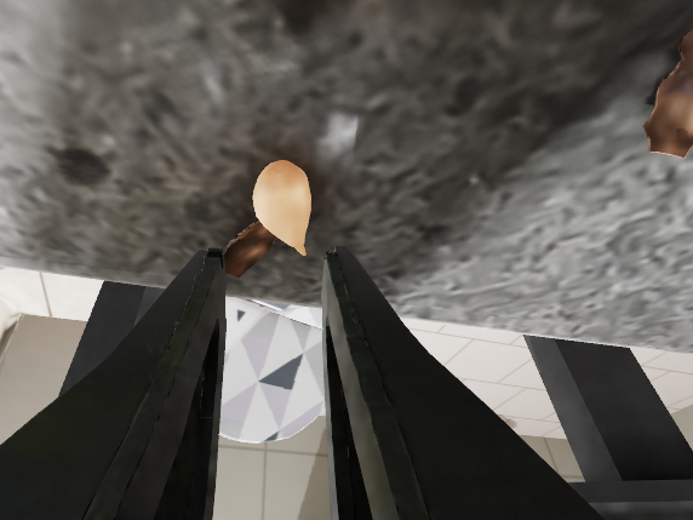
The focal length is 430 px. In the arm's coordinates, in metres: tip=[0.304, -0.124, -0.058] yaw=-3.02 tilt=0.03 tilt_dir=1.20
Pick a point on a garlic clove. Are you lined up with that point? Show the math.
Garlic clove: at (276, 188)
Going straight down, the gripper lands at: (275, 218)
Error right in the picture ~ 0.000 m
Error up in the picture ~ 0.009 m
Picture right, in the arm's axes = (cos(yaw), sin(yaw)) = (cos(-3.02), sin(-3.02)) = (-0.993, -0.121)
Picture up, in the arm's axes = (-sin(yaw), cos(yaw)) = (0.121, -0.993)
Move = error right * picture right + error up * picture up = 0.000 * (-0.993, -0.121) + 0.009 * (0.121, -0.993) = (0.001, -0.009) m
Goal = tip + move = (0.304, -0.124) + (0.001, -0.009) = (0.305, -0.133) m
Length of the move = sqrt(0.001**2 + (-0.009)**2) = 0.009 m
Lined up (within 0.02 m)? 0.009 < 0.02, so yes
